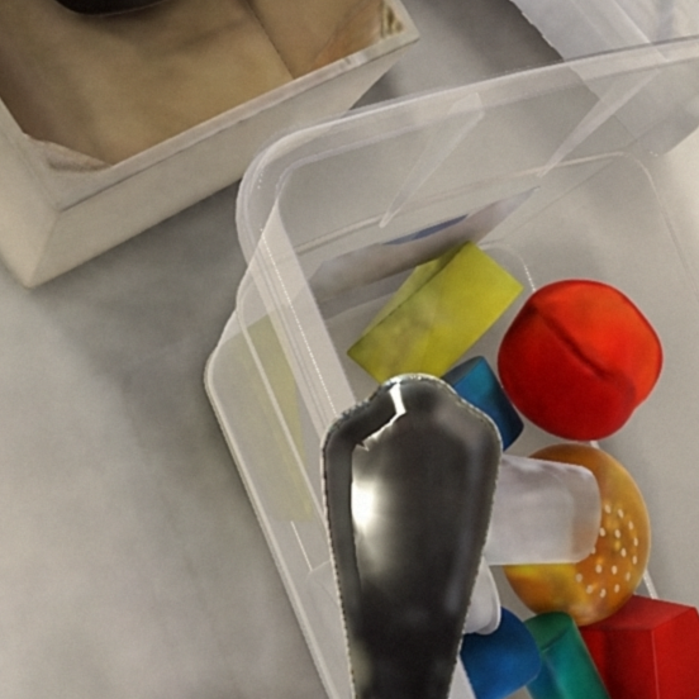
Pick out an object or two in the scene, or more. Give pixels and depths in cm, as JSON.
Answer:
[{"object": "toy yellow slanted block", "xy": [433, 291], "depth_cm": 27.3}, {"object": "red toy", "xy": [614, 364], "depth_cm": 26.9}]

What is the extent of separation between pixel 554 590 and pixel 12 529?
0.19m

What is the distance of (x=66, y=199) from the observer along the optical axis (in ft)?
0.59

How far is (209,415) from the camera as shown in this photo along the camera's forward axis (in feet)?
0.83

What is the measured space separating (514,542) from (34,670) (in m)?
0.15

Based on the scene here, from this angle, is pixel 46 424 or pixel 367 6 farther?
pixel 367 6

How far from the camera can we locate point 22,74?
0.24 meters

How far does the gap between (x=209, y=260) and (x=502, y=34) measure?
0.18m

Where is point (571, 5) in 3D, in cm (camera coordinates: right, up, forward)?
(7.3, 11.3, 26.8)

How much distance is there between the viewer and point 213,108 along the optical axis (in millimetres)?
273

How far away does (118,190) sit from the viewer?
7.65 inches

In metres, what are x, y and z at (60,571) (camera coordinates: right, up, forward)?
(-0.086, -0.066, 0.219)

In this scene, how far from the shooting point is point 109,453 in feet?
0.77

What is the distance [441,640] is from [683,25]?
319 mm

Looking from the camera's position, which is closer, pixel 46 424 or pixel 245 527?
pixel 46 424

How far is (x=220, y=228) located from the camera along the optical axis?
10.60 inches

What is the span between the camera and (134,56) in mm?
263
